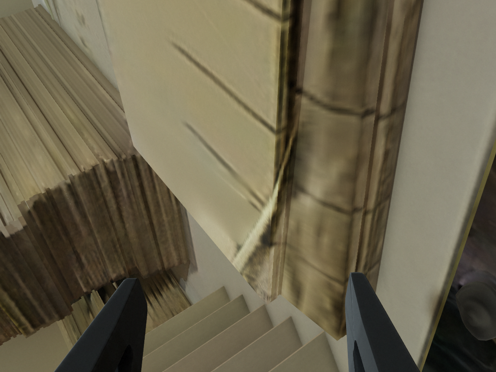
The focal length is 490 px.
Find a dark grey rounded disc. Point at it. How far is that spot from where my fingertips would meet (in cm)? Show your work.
Where the fingertips would meet: at (244, 288), depth ≈ 12.4 cm
Dark grey rounded disc: at (489, 310), depth ≈ 77.7 cm
Forward = object depth - fingertip depth = 77.7 - 12.4 = 65.3 cm
Right of the fingertips ≈ 34.3 cm
Down from the fingertips ≈ 19.4 cm
Total distance = sqrt(forward^2 + right^2 + down^2) = sqrt(65.3^2 + 34.3^2 + 19.4^2) = 76.3 cm
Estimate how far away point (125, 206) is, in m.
0.547
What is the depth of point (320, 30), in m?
0.185
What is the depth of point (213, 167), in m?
0.296
